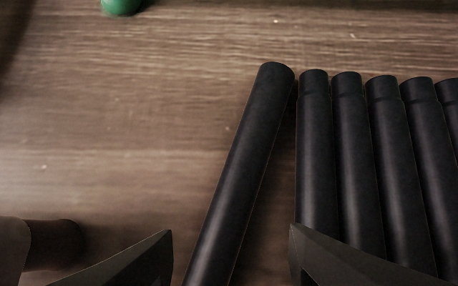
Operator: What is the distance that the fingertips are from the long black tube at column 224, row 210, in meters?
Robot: roughly 0.045 m
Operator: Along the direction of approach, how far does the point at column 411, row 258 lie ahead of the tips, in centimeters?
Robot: roughly 3.1 cm
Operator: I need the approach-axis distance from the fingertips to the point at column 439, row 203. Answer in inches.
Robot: roughly 1.9 in
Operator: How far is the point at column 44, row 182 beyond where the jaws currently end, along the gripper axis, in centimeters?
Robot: roughly 7.3 cm
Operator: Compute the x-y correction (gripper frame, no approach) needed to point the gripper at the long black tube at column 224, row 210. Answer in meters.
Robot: left 0.003 m, then down 0.012 m
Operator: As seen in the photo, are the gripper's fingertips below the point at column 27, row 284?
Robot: no
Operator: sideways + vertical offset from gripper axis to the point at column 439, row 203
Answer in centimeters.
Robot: right 11.0 cm, then down 1.1 cm
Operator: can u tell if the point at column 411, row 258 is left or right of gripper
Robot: right
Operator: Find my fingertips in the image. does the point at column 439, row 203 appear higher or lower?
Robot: higher
